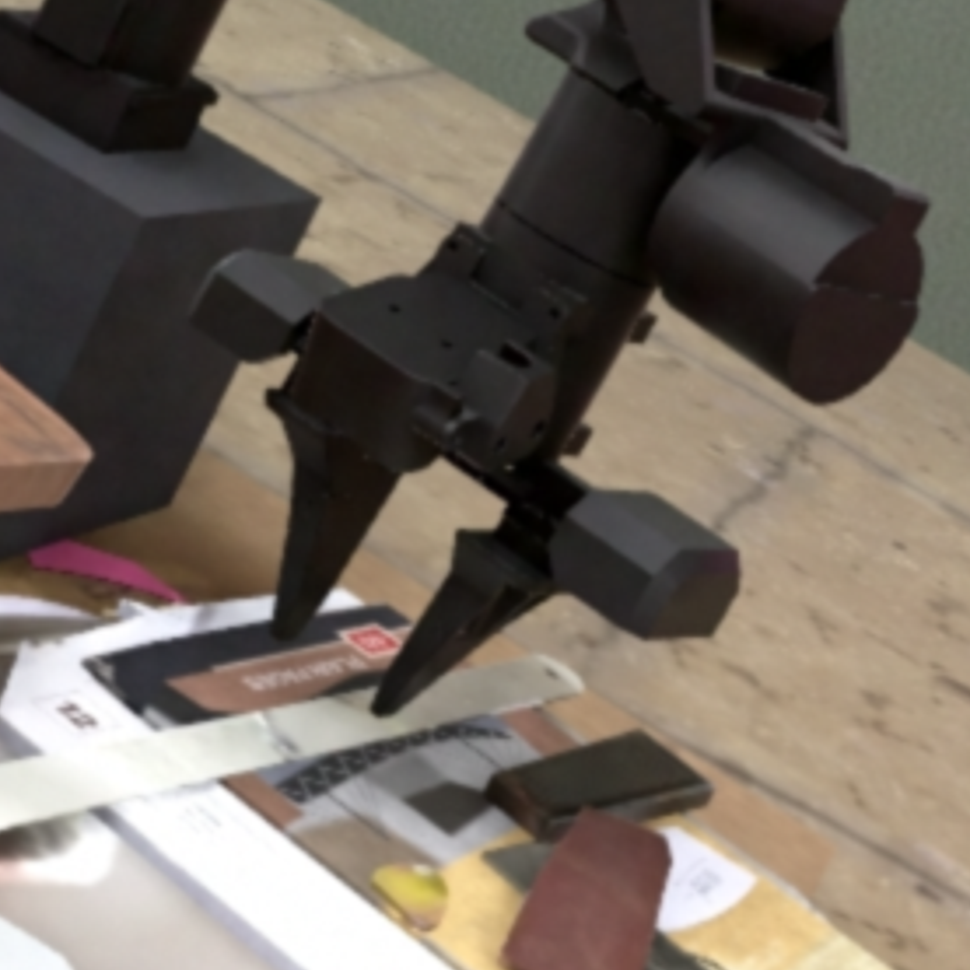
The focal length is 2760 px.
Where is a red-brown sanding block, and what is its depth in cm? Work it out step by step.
Pixel: (569, 954)
Opposite edges: (532, 883), (650, 942)
Size in the image = sqrt((650 - 532)^2 + (942 - 883)^2) = 132 px
Real size ≈ 3.9 cm
Depth = focal length * real size / size in the image = 2760 * 3.9 / 132 = 81.5 cm
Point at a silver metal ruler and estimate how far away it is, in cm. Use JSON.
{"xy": [47, 775], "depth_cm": 75.1}
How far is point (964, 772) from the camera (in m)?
1.313
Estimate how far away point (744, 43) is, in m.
0.823
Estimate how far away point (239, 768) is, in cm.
81.0
